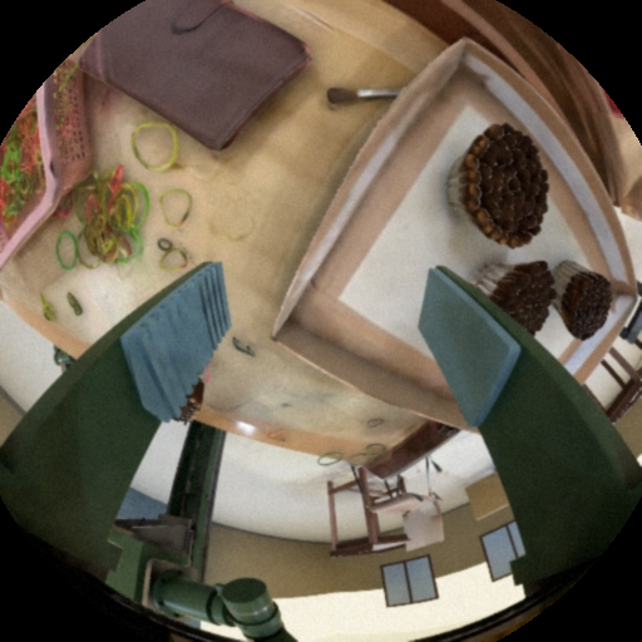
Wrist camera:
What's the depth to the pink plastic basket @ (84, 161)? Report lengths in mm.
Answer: Approximately 102 mm.
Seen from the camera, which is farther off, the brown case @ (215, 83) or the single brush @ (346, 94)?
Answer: The single brush.
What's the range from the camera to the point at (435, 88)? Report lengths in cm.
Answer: Approximately 10.1 cm.
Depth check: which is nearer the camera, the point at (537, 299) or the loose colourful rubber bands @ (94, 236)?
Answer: The point at (537, 299).
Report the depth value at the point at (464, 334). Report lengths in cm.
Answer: Approximately 5.3 cm.
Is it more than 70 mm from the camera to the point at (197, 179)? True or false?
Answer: True.
